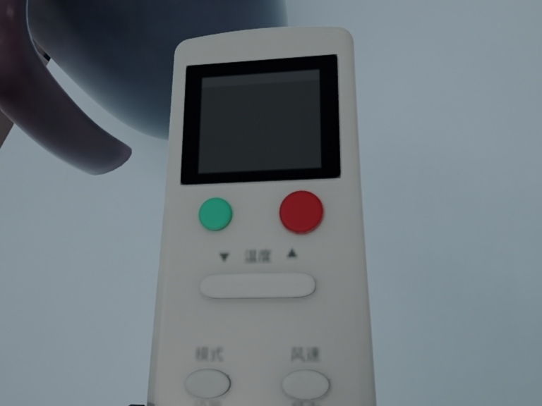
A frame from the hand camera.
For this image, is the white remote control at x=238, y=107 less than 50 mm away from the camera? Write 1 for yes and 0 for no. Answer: 0
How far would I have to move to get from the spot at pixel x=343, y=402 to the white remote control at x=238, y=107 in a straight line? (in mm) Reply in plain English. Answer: Just about 58 mm.
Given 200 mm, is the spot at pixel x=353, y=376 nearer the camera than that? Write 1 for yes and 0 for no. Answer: 1
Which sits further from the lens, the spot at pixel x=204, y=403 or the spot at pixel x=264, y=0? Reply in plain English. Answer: I'd go with the spot at pixel x=264, y=0.
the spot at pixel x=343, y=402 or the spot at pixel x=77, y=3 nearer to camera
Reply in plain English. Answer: The spot at pixel x=343, y=402 sits closer.
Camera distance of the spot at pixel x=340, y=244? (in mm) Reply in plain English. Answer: I'd say 106 mm.
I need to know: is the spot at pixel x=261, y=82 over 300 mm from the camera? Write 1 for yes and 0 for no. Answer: 0
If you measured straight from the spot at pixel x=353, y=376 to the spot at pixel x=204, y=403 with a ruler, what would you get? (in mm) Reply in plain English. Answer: About 26 mm, straight-line.
